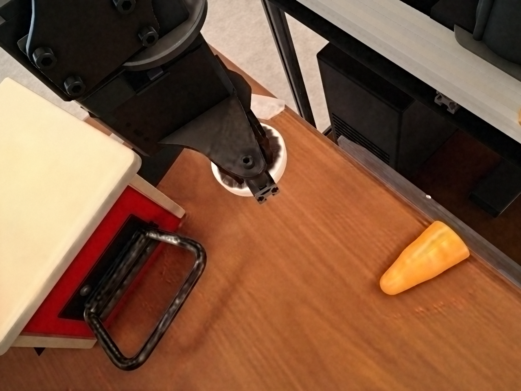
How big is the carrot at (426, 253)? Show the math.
Real size ~ 5.9 cm
Edge pixels: (379, 281), (458, 235)
Apparent size = sqrt((458 - 379)**2 + (281 - 235)**2) = 91 px
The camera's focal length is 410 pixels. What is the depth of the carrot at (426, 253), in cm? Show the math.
Depth = focal length * real size / apparent size = 410 * 5.9 / 91 = 26.6 cm
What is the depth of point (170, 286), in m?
0.34
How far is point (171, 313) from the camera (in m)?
0.28
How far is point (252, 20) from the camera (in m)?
1.29
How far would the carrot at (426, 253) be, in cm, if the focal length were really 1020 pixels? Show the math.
Depth = focal length * real size / apparent size = 1020 * 5.9 / 91 = 66.1 cm
